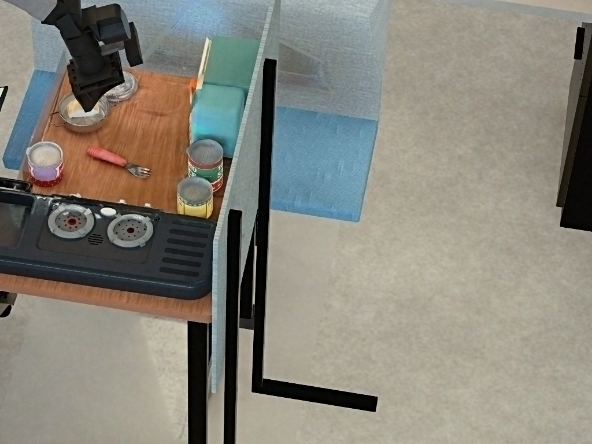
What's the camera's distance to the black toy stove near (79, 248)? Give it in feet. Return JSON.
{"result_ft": 11.9}

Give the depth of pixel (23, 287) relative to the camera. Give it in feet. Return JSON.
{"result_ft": 11.9}

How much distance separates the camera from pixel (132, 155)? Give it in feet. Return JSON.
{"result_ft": 12.6}

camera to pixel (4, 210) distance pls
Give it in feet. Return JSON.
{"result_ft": 12.2}

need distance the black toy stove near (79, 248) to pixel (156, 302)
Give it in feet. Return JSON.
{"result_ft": 0.6}

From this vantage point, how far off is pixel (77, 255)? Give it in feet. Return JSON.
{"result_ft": 11.9}

